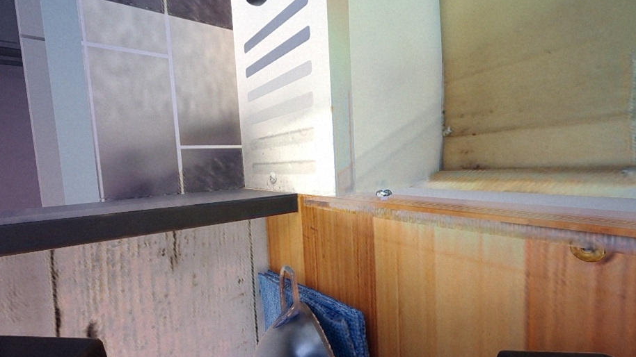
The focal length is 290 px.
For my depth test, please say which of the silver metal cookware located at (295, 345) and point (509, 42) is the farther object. point (509, 42)
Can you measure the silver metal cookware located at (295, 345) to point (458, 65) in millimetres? 196 mm
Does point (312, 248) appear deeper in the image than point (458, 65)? nope
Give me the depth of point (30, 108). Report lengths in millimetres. 615 mm
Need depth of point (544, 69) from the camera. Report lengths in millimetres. 159 mm
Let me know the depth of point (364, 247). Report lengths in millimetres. 136 mm
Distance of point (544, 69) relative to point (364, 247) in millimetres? 139 mm
